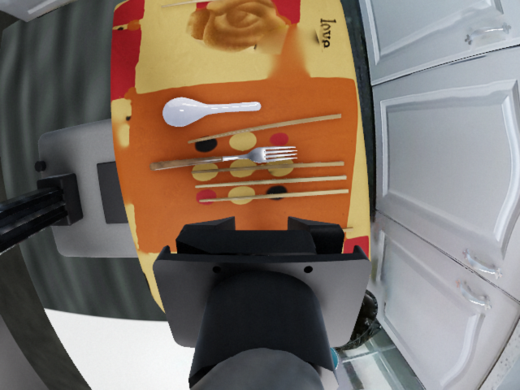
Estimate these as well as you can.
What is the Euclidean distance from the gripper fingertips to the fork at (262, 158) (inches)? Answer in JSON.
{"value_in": 7.1}
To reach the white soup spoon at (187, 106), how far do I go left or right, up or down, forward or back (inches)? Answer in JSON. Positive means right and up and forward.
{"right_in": -4.2, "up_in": 3.7, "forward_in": 7.1}
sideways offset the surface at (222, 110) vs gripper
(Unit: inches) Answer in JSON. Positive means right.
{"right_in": -2.2}
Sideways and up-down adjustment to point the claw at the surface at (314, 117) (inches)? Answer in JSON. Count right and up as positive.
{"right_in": 3.1, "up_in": 3.0}
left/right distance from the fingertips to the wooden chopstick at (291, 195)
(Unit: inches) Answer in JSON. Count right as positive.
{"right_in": 1.8}
